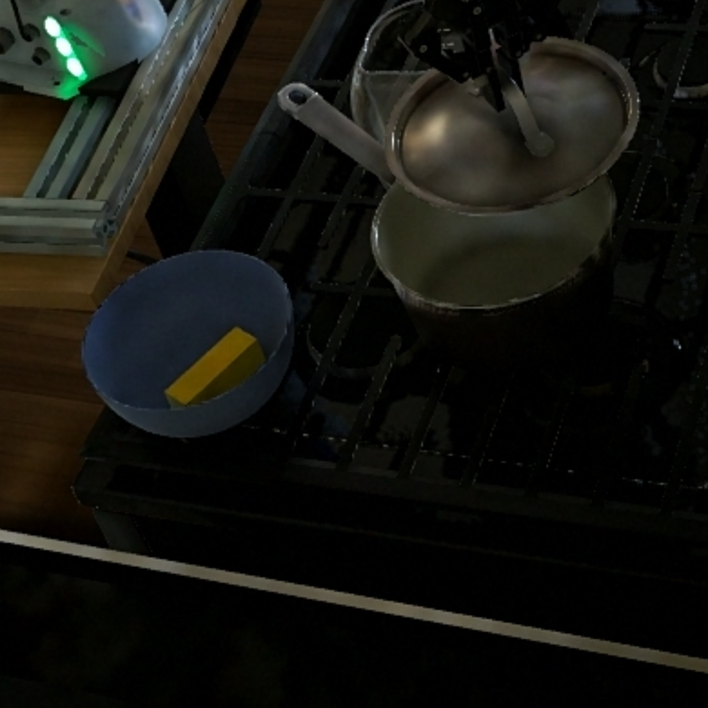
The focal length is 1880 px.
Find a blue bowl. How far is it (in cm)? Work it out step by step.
Position in the image: (162, 325)
Opposite edges: (82, 344), (293, 344)
Size in pixels = 293 - 82 = 211 px
Actual size ≈ 17.4 cm
Depth = focal length * actual size / size in pixels = 1880 * 17.4 / 211 = 155.0 cm
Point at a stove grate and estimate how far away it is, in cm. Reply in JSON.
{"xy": [111, 429], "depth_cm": 150.1}
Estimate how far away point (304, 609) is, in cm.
136.7
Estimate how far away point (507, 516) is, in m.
1.37
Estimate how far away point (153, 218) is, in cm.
201.7
